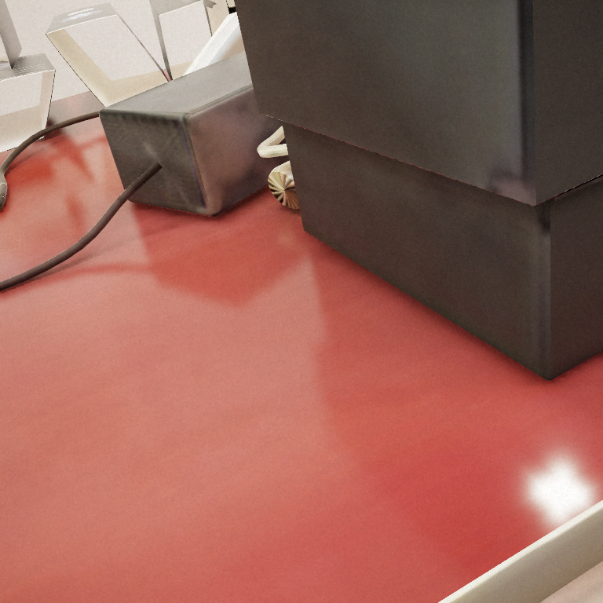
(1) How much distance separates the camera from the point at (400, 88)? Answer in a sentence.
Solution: The range from the camera to the point at (400, 88) is 9.0 inches.
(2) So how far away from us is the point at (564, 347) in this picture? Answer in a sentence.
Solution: Seen from the camera, the point at (564, 347) lies at a depth of 9.3 inches.
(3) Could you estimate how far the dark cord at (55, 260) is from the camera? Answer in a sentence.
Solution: The picture puts the dark cord at (55, 260) at a depth of 15.7 inches.
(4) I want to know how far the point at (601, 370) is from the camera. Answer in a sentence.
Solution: The camera sees the point at (601, 370) at a depth of 9.4 inches.
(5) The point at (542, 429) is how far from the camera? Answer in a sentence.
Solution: The point at (542, 429) is at a depth of 8.7 inches.
